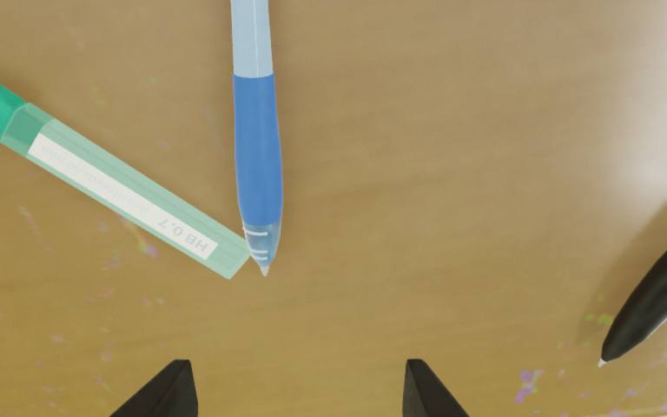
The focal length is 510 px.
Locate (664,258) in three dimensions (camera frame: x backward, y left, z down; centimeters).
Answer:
(-14.0, -9.2, 1.4)

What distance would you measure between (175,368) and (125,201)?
0.055m

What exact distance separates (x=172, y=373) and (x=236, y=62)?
65 millimetres

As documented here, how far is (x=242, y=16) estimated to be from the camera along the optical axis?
105 mm

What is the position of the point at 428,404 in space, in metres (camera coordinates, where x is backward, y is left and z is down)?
(-0.077, -0.014, 0.030)

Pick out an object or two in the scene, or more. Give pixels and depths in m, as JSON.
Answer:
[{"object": "blue ballpoint pen", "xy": [258, 99], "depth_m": 0.112}, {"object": "clear green lead case", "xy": [152, 216], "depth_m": 0.130}, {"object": "black mechanical pencil", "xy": [631, 325], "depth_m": 0.146}]

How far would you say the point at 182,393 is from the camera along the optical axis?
9.0 cm

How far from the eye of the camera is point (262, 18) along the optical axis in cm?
10.6

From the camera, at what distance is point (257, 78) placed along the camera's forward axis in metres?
0.110

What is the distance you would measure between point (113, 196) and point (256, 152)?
4.0 centimetres

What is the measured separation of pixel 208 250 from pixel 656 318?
12.6 cm

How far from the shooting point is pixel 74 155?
0.401 feet

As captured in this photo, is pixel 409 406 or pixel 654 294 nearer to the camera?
pixel 409 406

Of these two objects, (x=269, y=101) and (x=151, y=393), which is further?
(x=269, y=101)

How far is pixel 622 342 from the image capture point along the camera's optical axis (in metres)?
0.149

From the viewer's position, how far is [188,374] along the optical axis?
0.306ft

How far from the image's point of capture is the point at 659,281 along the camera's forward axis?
14.0 centimetres

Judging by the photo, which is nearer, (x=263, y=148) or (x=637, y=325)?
(x=263, y=148)
